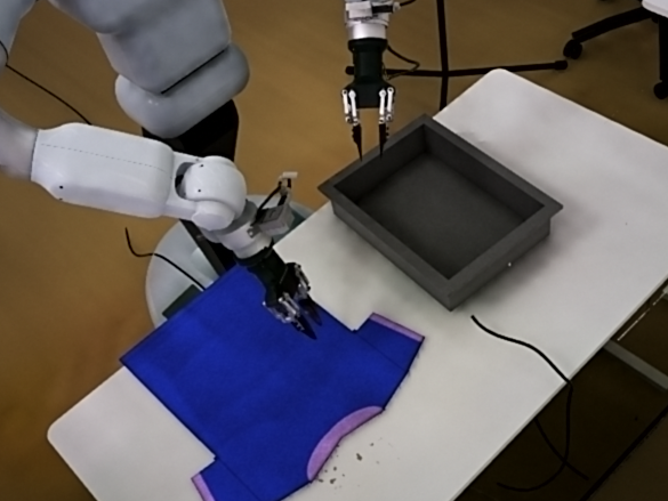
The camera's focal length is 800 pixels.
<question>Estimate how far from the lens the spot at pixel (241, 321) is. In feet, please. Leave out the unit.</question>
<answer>4.8</answer>
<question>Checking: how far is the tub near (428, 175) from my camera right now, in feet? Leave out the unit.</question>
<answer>5.3</answer>
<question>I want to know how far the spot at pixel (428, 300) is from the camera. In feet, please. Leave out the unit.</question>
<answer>4.7</answer>
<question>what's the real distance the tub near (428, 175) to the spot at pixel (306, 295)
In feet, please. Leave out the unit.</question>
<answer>1.5</answer>
